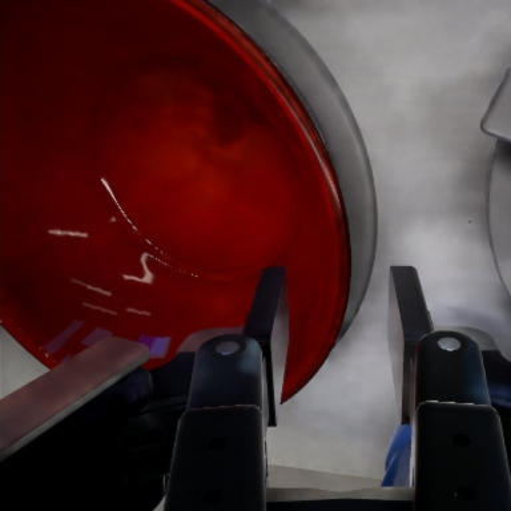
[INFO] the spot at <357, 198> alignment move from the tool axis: right: 0.6 cm / up: 1.5 cm
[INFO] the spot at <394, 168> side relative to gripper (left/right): right
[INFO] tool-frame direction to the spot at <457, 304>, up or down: down
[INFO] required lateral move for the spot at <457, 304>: right
